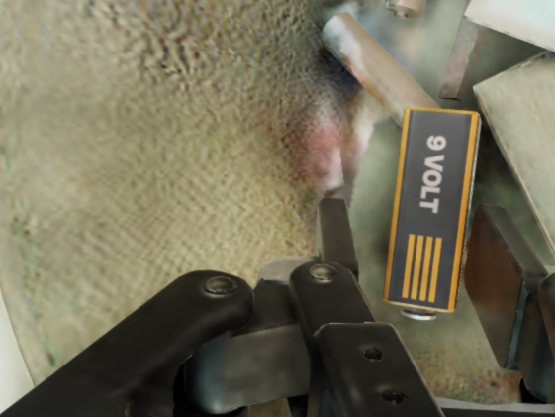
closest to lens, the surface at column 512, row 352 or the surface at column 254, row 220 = surface at column 512, row 352
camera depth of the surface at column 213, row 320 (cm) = 11
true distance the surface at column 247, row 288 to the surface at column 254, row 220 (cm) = 6
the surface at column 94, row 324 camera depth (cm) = 13
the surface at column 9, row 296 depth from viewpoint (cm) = 11
